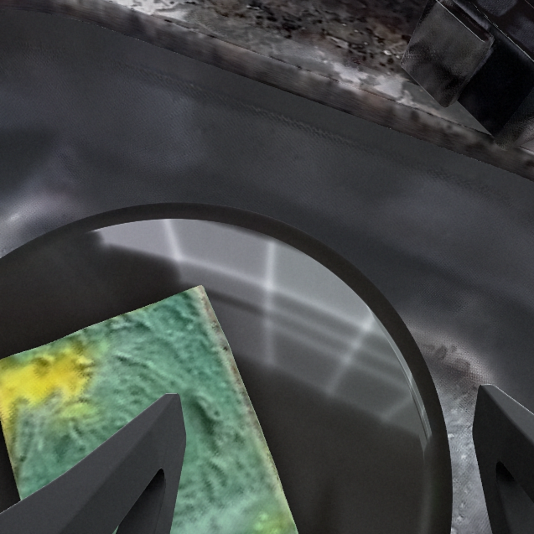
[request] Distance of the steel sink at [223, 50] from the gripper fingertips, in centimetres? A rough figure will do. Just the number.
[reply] 18
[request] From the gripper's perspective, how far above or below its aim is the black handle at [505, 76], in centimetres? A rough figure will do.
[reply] 5 up
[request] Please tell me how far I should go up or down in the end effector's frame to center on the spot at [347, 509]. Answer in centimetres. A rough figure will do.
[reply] 8 down
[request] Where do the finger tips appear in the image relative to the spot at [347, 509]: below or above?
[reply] above
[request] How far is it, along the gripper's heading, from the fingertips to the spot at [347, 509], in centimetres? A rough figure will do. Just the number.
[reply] 4
